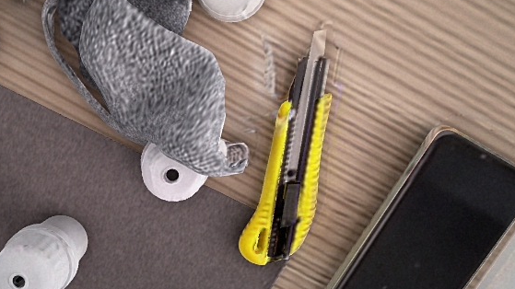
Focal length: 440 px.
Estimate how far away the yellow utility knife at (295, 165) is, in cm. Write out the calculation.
True size ≈ 15.1 cm
Endpoints: (265, 264), (328, 59)
Apparent size = sqrt((328 - 265)^2 + (264 - 59)^2) = 214 px
Depth = focal length * true size / apparent size = 440 * 15.1 / 214 = 31.0 cm
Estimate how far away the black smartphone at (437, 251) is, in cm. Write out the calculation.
True size ≈ 8.3 cm
Endpoints: (376, 210), (474, 276)
Apparent size = sqrt((474 - 376)^2 + (276 - 210)^2) = 118 px
Depth = focal length * true size / apparent size = 440 * 8.3 / 118 = 30.9 cm
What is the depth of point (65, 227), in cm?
31.7
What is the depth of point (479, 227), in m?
0.306
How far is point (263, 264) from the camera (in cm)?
31.8
